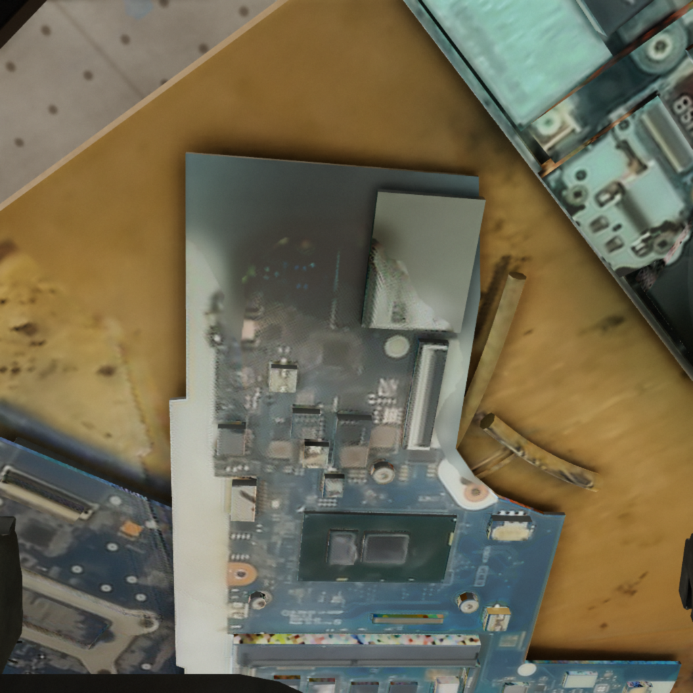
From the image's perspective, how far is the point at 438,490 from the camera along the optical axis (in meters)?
0.205

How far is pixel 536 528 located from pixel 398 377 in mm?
66

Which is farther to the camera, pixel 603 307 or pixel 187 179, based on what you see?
pixel 603 307

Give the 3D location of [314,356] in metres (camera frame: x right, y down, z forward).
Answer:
(-0.008, 0.002, 0.183)

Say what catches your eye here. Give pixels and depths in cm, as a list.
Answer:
- tan strip (484, 368): 18.8 cm

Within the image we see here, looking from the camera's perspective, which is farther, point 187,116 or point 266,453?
point 266,453

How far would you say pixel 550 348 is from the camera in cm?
19.0

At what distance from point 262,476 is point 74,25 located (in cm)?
80.9

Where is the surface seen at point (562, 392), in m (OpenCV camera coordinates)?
(0.056, 0.012, 0.197)

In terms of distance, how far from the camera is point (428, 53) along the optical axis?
15.4 cm

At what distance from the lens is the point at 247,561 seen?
0.695 ft

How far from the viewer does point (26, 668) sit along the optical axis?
23.6 cm

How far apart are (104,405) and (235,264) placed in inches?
2.28

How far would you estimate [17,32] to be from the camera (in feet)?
2.795

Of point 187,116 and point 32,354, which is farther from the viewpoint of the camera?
point 32,354

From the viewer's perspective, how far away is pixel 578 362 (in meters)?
0.192

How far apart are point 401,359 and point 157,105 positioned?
80 mm

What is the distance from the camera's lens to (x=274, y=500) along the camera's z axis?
0.664 feet
